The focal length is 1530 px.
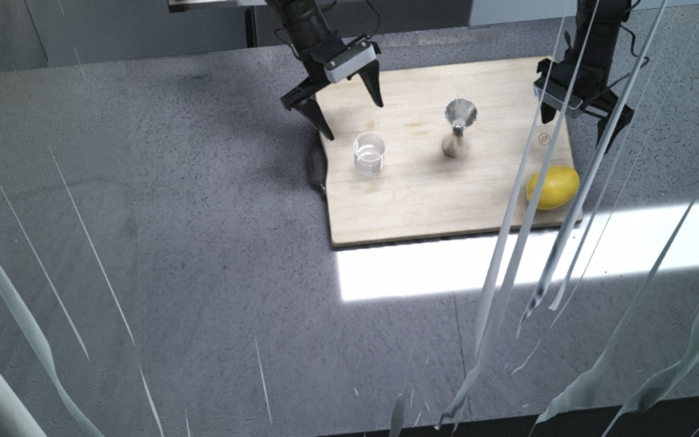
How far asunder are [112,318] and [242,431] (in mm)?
255

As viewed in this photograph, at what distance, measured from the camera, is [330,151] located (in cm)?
229.8

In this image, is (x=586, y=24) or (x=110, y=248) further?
(x=110, y=248)

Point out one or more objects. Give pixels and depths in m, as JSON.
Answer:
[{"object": "silver metal jigger", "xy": [457, 141], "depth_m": 2.265}, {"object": "clear beaker", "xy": [373, 143], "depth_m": 2.268}]

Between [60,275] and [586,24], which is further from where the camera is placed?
[60,275]

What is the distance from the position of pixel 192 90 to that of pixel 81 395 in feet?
1.651

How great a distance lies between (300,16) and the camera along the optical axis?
2125mm

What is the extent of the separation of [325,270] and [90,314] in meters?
0.348

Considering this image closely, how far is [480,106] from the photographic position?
91.70 inches

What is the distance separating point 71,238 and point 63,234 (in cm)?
1.3

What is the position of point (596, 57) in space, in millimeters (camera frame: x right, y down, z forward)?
(337, -220, 2085)

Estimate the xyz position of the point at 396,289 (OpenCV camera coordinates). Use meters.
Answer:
(0.070, 0.105, 2.239)

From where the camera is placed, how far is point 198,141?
2.323m

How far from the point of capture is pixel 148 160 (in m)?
2.311

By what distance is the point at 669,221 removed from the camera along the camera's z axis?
2283 millimetres

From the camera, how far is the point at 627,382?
2.191 metres

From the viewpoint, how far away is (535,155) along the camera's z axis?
2300 millimetres
